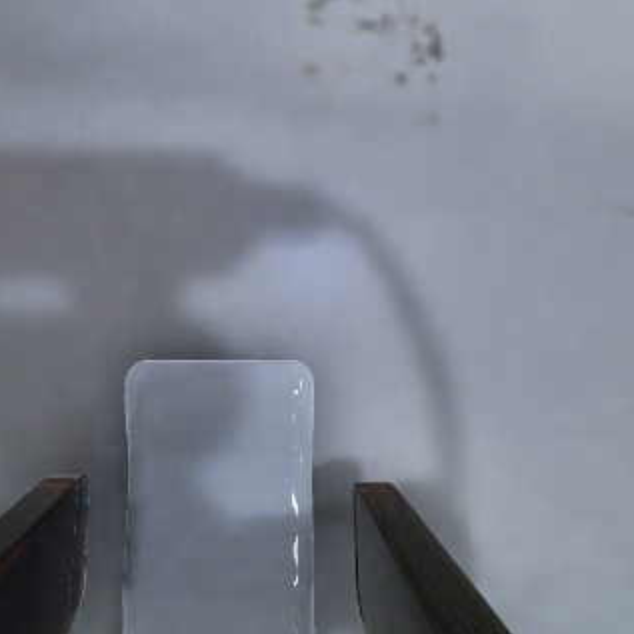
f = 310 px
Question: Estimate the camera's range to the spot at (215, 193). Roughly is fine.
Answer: 6 cm

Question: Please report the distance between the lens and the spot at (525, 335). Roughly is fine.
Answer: 8 cm

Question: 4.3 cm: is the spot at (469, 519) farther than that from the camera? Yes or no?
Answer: Yes

